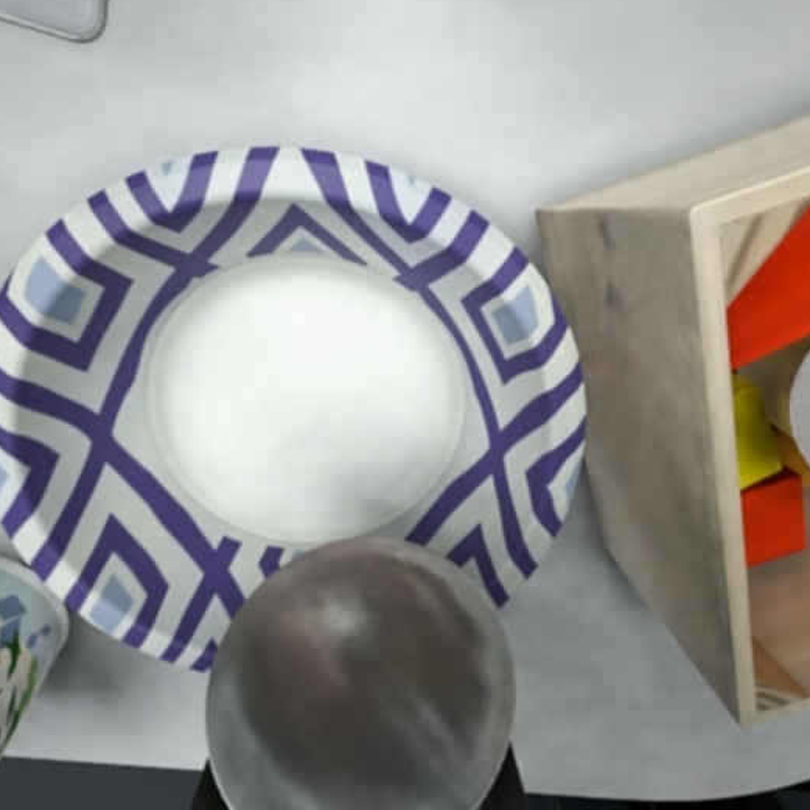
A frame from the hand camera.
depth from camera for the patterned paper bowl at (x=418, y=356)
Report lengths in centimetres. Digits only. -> 13.5
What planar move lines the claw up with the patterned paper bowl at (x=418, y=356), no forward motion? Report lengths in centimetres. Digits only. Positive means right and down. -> [1.6, -6.3]
